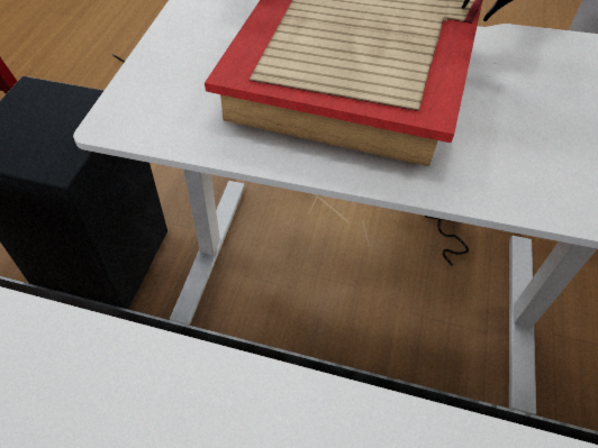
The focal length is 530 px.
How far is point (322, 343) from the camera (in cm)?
156.1
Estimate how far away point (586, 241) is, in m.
0.849
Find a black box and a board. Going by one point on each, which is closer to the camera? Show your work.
Black box: at (103, 243), depth ≈ 140.6 cm
Board: at (450, 64), depth ≈ 97.1 cm
Compare the depths: 97.1 < 140.6
Closer: board
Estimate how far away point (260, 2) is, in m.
1.131
